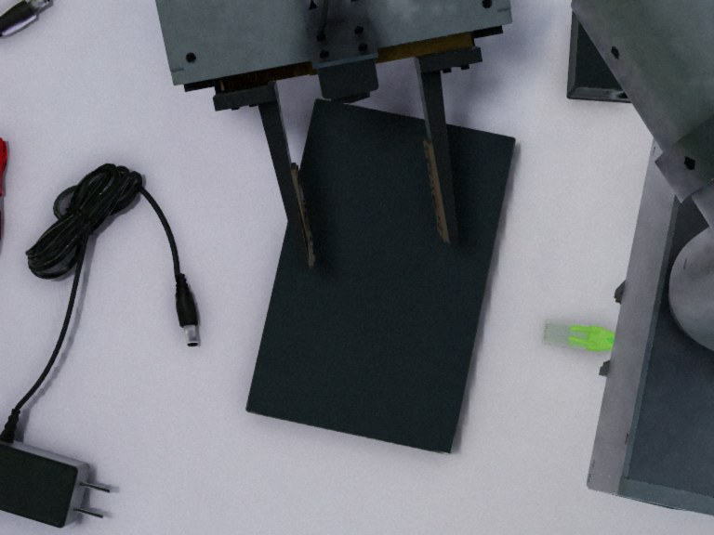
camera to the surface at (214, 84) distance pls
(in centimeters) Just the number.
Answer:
61.5
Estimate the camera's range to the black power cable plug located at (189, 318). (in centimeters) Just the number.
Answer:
68.2
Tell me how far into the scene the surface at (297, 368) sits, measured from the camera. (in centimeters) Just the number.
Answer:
66.3
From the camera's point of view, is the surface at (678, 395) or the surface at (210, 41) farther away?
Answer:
surface at (210, 41)
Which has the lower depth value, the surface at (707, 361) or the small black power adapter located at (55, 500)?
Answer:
surface at (707, 361)
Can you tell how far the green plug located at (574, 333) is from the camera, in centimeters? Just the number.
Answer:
67.4
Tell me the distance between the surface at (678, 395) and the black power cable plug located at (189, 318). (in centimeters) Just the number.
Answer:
28.5
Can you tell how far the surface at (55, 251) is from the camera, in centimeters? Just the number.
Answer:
67.9
